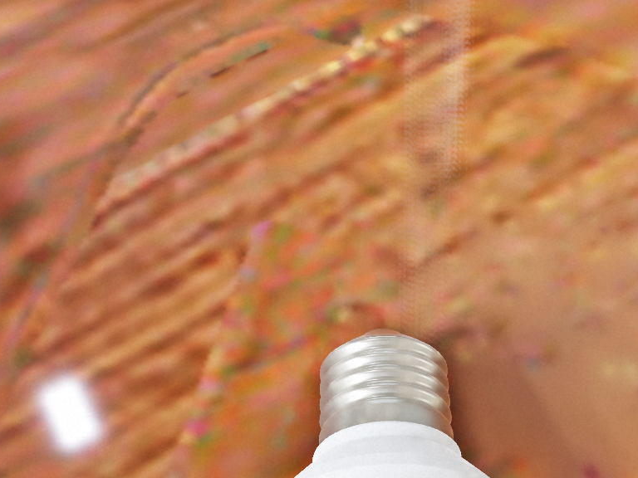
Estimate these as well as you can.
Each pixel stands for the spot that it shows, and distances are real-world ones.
| distance from the spot at (370, 326) to the spot at (392, 185) | 3.6 centimeters. |
| estimated depth of the spot at (370, 326) | 22.4 centimeters. |
| the spot at (609, 251) camera range | 22.7 centimeters. |
| measured depth of the spot at (238, 80) | 25.2 centimeters. |
| the spot at (392, 185) camera range | 23.8 centimeters. |
| sensor-to-spot at (139, 138) distance | 24.7 centimeters. |
| the spot at (228, 288) observed depth | 22.9 centimeters. |
